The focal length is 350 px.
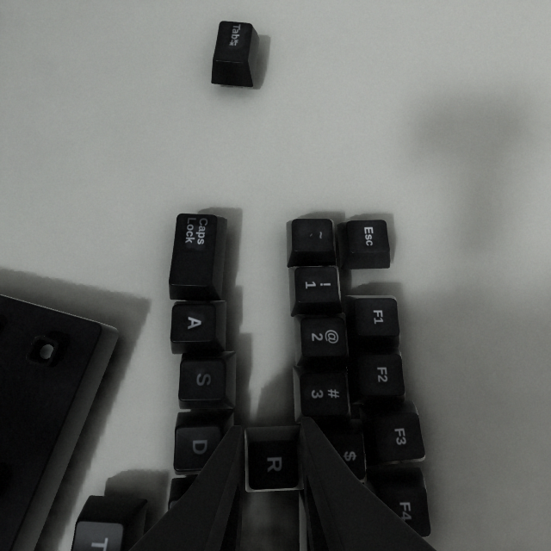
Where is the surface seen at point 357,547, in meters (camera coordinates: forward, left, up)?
(0.051, -0.012, -0.040)

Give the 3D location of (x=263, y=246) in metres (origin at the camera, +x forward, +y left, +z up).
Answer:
(0.137, 0.005, 0.011)

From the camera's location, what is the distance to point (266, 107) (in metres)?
0.155

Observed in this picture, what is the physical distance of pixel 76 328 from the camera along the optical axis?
0.362 feet

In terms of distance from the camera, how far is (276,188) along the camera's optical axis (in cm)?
14.4

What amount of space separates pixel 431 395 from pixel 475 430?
18 millimetres

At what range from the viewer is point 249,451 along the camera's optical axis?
0.104 metres

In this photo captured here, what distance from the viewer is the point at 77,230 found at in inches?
5.41

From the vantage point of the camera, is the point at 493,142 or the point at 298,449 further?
the point at 493,142

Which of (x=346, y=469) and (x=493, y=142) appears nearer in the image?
(x=346, y=469)

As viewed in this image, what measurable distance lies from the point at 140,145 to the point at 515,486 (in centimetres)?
18.6

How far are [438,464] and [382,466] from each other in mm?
19

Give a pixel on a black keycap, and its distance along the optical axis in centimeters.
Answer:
(206, 382), 10.9 centimeters

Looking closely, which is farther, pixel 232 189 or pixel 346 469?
pixel 232 189

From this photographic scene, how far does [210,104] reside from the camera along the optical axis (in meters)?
0.155

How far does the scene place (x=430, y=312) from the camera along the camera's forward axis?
5.13 inches

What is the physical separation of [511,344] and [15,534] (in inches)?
6.50

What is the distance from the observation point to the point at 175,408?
120 millimetres
